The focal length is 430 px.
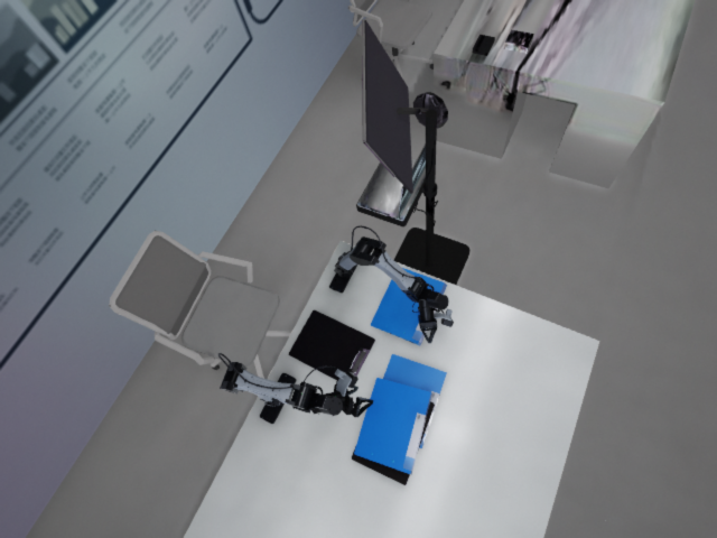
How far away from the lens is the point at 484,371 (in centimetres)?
173.7

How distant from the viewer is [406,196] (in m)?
1.84

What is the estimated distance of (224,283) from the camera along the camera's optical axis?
2417 mm

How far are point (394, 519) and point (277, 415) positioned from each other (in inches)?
23.21

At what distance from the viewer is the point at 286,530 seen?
160.1cm

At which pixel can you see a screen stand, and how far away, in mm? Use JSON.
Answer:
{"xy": [388, 99], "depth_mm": 1524}

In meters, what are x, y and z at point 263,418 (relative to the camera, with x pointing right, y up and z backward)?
(-0.385, -0.608, -1.762)

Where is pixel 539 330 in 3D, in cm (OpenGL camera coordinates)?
(74.1, -25.0, -177.5)

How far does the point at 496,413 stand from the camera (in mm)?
1667

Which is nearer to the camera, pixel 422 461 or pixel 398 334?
pixel 422 461

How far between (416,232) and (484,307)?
3.534 ft

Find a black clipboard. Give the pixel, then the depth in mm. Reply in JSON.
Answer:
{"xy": [316, 333], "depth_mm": 1895}

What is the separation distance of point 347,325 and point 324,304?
151mm

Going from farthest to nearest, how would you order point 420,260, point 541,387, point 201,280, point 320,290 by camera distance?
1. point 420,260
2. point 201,280
3. point 320,290
4. point 541,387

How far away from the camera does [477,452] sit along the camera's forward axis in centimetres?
162.0

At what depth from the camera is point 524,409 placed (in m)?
1.66

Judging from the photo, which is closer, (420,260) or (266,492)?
(266,492)

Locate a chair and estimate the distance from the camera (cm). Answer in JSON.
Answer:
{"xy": [225, 311], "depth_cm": 234.2}

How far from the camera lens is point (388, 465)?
160.1 centimetres

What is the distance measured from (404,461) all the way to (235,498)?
67.3 cm

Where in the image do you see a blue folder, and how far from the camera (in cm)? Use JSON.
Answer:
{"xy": [430, 376], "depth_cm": 174.2}
